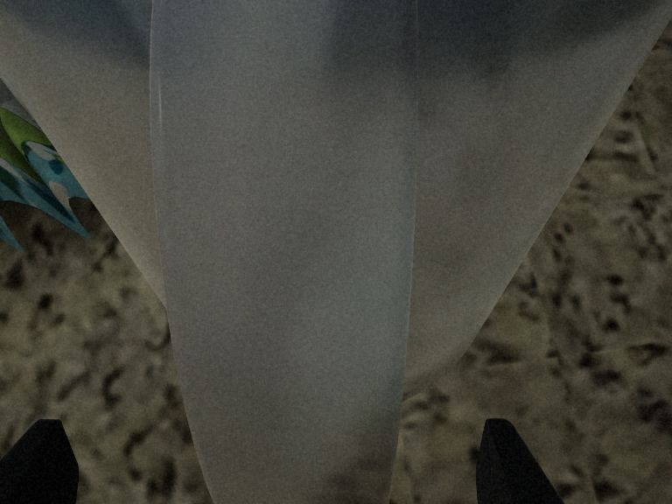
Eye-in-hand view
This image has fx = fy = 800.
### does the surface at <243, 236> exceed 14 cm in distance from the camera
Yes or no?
No

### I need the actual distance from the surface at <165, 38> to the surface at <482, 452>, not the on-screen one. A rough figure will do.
The vector from the surface at <165, 38> to the surface at <482, 452> has a length of 7 cm.

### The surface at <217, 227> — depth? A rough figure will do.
From the viewpoint of this photo, the surface at <217, 227> is 8 cm away.

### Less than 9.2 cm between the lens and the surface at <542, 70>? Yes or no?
No

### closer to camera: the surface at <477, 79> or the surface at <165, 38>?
From the camera's viewpoint, the closer of the surface at <477, 79> and the surface at <165, 38> is the surface at <165, 38>.

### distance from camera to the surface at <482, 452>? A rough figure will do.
The estimated depth of the surface at <482, 452> from the camera is 12 cm.

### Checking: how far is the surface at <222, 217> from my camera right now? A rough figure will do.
The surface at <222, 217> appears at a camera distance of 8 cm.

